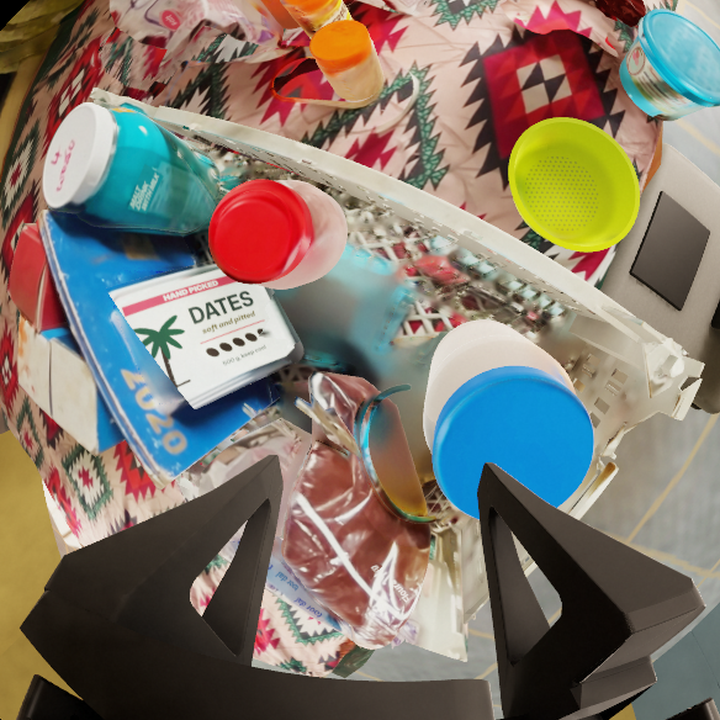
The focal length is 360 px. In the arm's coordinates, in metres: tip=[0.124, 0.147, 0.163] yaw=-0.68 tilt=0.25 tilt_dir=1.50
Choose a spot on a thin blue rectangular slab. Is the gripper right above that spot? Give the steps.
Thin blue rectangular slab: pixel (95, 332)
Going straight down, the gripper lands at: (422, 350)
Error right in the image ≈ -0.202 m
Error up in the image ≈ 0.033 m
Image right, in the arm's axes = (cos(yaw), sin(yaw)) = (cos(-0.68), sin(-0.68)) = (0.778, -0.629)
Image up, in the arm's axes = (-sin(yaw), cos(yaw)) = (0.629, 0.778)
Move = error right × image right + error up × image up = -0.202 × (0.778, -0.629) + 0.033 × (0.629, 0.778) = (-0.136, 0.153) m
Target = tip + move = (0.124, 0.147) + (-0.136, 0.153) = (-0.012, 0.300) m
Distance to move = √((-0.136)² + 0.153²) = 0.205 m
Lined up (within 0.02 m)? 0.205 ≥ 0.02, so no
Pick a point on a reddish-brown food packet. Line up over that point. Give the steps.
Reddish-brown food packet: pixel (360, 555)
Going straight down, the gripper lands at: (422, 350)
Error right in the image ≈ -0.022 m
Error up in the image ≈ -0.104 m
Image right, in the arm's axes = (cos(yaw), sin(yaw)) = (cos(-0.68), sin(-0.68)) = (0.778, -0.629)
Image up, in the arm's axes = (-sin(yaw), cos(yaw)) = (0.629, 0.778)
Move = error right × image right + error up × image up = -0.022 × (0.778, -0.629) + (-0.104) × (0.629, 0.778) = (-0.083, -0.067) m
Target = tip + move = (0.124, 0.147) + (-0.083, -0.067) = (0.041, 0.080) m
Distance to move = √((-0.083)² + (-0.067)²) = 0.107 m
Lined up to begin with (within 0.02 m)? 0.107 ≥ 0.02, so no
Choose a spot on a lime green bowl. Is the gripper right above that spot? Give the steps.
Lime green bowl: pixel (565, 162)
Going straight down, the gripper lands at: (422, 350)
Error right in the image ≈ 0.123 m
Error up in the image ≈ 0.186 m
Image right, in the arm's axes = (cos(yaw), sin(yaw)) = (cos(-0.68), sin(-0.68)) = (0.778, -0.629)
Image up, in the arm's axes = (-sin(yaw), cos(yaw)) = (0.629, 0.778)
Move = error right × image right + error up × image up = 0.123 × (0.778, -0.629) + 0.186 × (0.629, 0.778) = (0.213, 0.067) m
Target = tip + move = (0.124, 0.147) + (0.213, 0.067) = (0.337, 0.214) m
Distance to move = √(0.213² + 0.067²) = 0.223 m
Lined up (within 0.02 m)? 0.223 ≥ 0.02, so no
